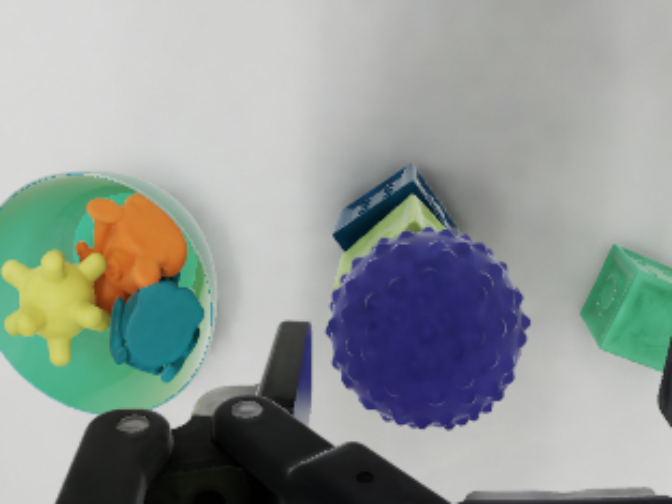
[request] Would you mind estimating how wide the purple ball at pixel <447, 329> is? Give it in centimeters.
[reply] 8.0 centimetres
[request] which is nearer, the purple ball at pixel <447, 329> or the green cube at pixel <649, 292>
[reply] The purple ball
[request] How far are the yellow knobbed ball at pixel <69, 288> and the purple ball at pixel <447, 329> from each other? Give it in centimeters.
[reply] 23.6 centimetres
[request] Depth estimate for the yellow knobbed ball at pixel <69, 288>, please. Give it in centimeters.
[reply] 38.2 centimetres
